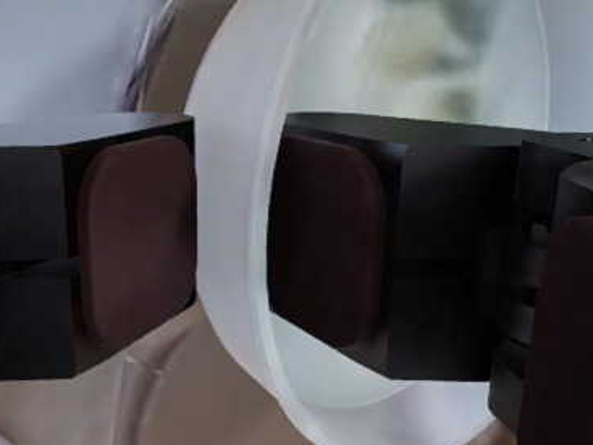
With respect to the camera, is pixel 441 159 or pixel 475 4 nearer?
pixel 441 159

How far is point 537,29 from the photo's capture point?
0.201m

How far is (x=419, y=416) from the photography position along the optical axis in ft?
0.604

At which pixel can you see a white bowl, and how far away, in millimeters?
(272, 39), 130 millimeters

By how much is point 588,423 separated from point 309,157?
2.39 inches

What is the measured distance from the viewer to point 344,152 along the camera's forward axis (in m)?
0.109

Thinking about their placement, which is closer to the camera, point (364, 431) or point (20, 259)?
point (20, 259)

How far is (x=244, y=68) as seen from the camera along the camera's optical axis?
13.4 centimetres

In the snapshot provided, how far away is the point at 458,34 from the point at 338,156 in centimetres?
7.6

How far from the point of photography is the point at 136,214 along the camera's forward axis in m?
0.112

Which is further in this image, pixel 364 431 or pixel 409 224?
pixel 364 431

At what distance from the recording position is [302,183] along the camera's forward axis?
0.390ft

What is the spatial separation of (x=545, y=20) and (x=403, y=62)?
59 mm

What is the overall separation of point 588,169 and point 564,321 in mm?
15

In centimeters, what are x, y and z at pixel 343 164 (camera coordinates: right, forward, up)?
(0.6, 11.0, 0.8)

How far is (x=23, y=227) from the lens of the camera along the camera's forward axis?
0.327ft

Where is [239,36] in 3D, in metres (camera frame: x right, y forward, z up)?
(-0.010, 0.140, 0.032)

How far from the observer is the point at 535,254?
9.5cm
